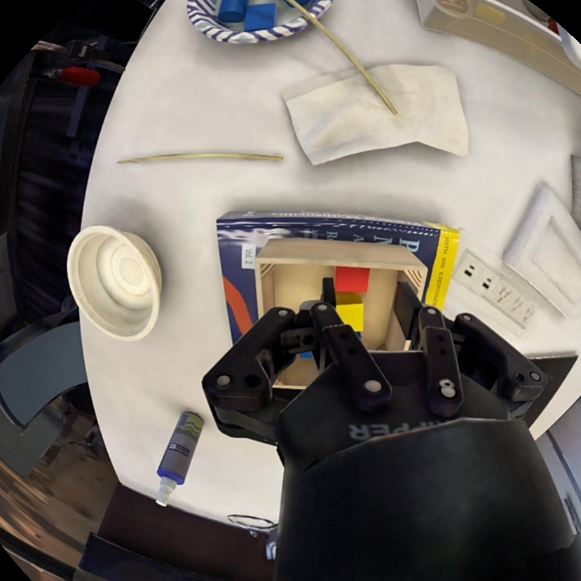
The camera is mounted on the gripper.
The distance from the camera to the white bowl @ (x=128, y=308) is 33.5 centimeters.
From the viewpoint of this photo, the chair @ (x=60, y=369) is 62.1 centimeters away.
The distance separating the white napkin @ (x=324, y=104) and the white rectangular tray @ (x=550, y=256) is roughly 35.5 centimeters.
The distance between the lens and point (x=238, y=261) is 26.1 centimeters.
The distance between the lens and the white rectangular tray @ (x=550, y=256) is 24.0 centimeters.
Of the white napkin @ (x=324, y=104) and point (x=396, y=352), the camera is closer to point (x=396, y=352).
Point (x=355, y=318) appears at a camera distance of 23.8 centimeters.
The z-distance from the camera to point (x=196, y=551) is 67.2 centimeters.
